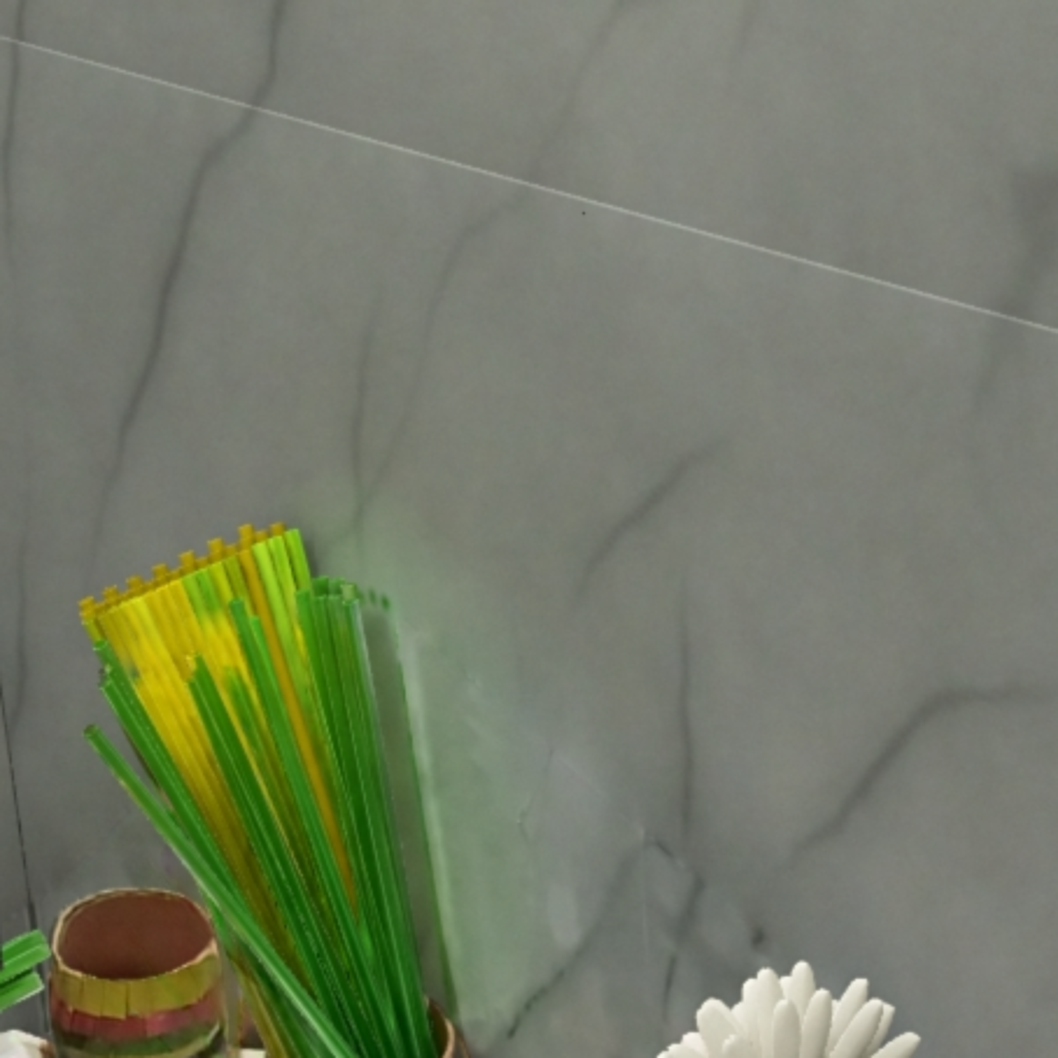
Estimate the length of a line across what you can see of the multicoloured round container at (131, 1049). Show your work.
Physical span ≈ 6.8 cm
Opposite edges: (49, 1005), (225, 995)
Span in pixels = √((225 - 49)² + (1005 - 995)²) = 176 px
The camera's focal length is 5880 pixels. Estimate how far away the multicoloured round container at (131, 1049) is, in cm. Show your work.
Depth = focal length · physical span / span in pixels = 5880 · 6.8 / 176 = 227.2 cm
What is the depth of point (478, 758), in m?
2.103
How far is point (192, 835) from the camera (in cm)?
207.2
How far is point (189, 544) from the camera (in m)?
2.243
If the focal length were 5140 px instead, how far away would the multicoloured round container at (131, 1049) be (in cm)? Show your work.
Depth = focal length · physical span / span in pixels = 5140 · 6.8 / 176 = 198.6 cm
